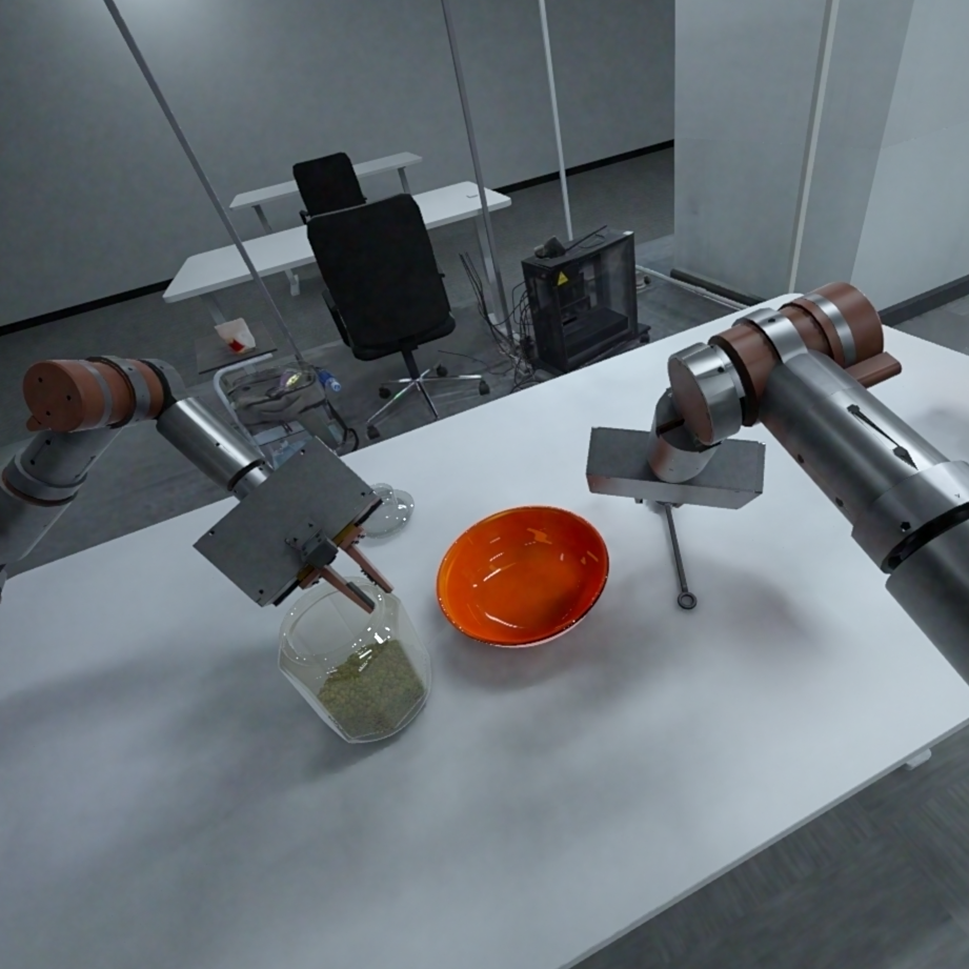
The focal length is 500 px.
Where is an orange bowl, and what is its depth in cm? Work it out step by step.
Pixel: (501, 601)
Edge pixels: (436, 576), (607, 576)
Apparent size = 607 - 436 = 171 px
True size ~ 20.0 cm
Distance = focal length * true size / apparent size = 500 * 20.0 / 171 = 58.5 cm
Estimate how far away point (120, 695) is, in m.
0.619
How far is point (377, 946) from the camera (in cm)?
39.6
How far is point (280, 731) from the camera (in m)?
0.547
